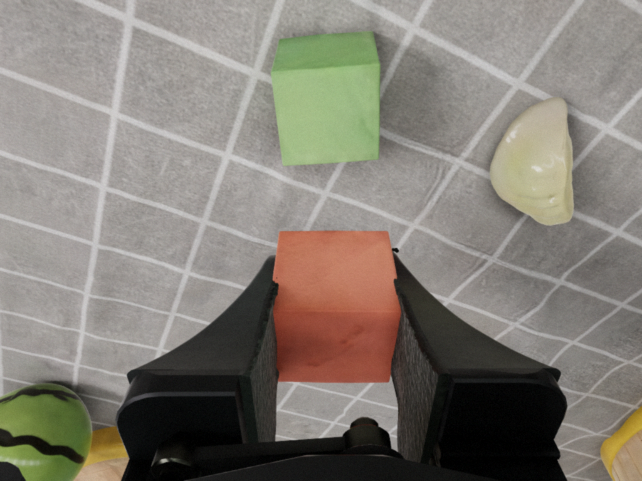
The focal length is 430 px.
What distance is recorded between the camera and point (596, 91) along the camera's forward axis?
0.172 metres

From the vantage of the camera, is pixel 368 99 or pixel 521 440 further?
pixel 368 99

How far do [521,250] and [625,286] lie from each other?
73 millimetres

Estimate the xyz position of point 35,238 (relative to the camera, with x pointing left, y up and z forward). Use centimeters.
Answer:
(14.6, 0.1, 22.2)

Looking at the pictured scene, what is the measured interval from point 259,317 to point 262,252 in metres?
0.123

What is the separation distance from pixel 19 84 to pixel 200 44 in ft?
0.250

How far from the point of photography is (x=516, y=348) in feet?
0.909

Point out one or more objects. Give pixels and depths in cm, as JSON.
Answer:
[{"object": "green cube block", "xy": [322, 125], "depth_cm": 14.6}, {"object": "orange cube block", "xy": [338, 289], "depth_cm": 11.9}]

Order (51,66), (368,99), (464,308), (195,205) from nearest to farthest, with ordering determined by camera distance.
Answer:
(368,99) < (51,66) < (195,205) < (464,308)

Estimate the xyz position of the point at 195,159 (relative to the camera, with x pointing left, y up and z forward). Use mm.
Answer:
(55, 36, 191)

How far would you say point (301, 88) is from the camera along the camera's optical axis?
0.453 feet

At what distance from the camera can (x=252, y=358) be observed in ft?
0.276

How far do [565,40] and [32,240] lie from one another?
0.257 meters

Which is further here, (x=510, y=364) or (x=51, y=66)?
(x=51, y=66)

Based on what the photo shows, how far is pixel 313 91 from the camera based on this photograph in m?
0.139

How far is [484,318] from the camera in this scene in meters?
0.260

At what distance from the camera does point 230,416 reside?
7.6cm

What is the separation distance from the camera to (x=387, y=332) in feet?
0.387
